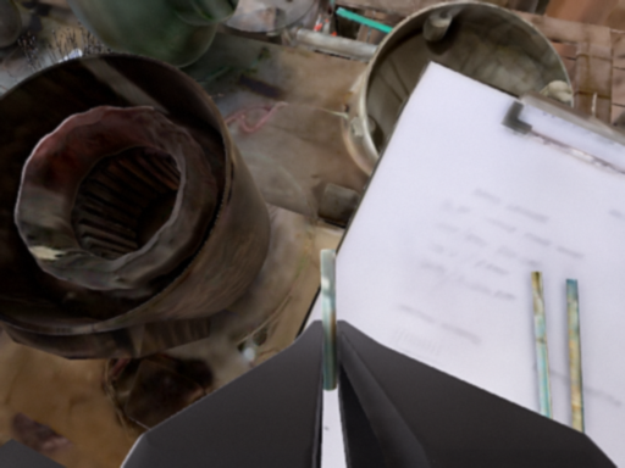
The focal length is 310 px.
distance from camera to the green strip at 377,26?
=> Looking through the camera, the green strip at 377,26 is about 39.8 cm away.
distance from camera to the point at 330,419?
=> The range from the camera to the point at 330,419 is 17.3 cm.
Estimate the camera's range to the motor stator housing at 110,305.
=> Looking through the camera, the motor stator housing at 110,305 is about 18.6 cm away.
Can you see whether the thin rod at 546,408 or the point at 272,297 is farther from the camera?
=> Ranking the thin rod at 546,408 and the point at 272,297 by depth, the farther comes out as the point at 272,297.
Can you estimate how far the point at 123,343 is from the motor stator housing at 110,305?
=> The direct distance between the motor stator housing at 110,305 and the point at 123,343 works out to 4.1 cm.
How much distance separates the camera from the point at 333,290?
=> The point at 333,290 sits 10.5 cm from the camera.
Tell me how far into the scene the point at 59,424 sits, measured from the camera.
=> The range from the camera to the point at 59,424 is 24.6 cm.
Is it the case that the point at 515,62 lies farther from the camera than the point at 120,262?
=> Yep
